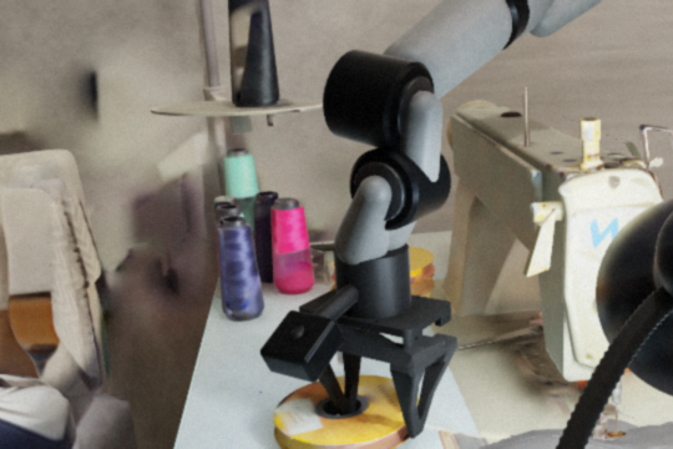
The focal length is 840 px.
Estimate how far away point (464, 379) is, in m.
0.763
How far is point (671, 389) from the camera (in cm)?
42.7
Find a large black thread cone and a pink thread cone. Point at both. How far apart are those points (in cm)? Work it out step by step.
Large black thread cone: at (262, 62), depth ≈ 86.8 cm
Pink thread cone: at (284, 220), depth ≈ 100.0 cm
Difference across the image ≈ 16.2 cm
Depth difference = 100.0 − 86.8 = 13.2 cm
Straight-line distance = √(difference across the image² + depth difference²) = √(16.2² + 13.2²) = 20.9 cm
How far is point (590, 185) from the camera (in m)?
0.571
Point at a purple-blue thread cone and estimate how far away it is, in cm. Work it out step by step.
Location: (244, 301)
Edges: (234, 215), (244, 321)
Span in pixels = √((244 − 234)² + (321 − 215)²) = 106 px
Physical span ≈ 12.0 cm
Depth = focal length × physical span ÷ span in pixels = 840 × 12.0 ÷ 106 = 95.1 cm
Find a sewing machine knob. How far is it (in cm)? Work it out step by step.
Location: (587, 160)
Edges: (591, 117), (591, 170)
Span in pixels = 170 − 117 = 53 px
Physical span ≈ 3.8 cm
Depth = focal length × physical span ÷ span in pixels = 840 × 3.8 ÷ 53 = 60.2 cm
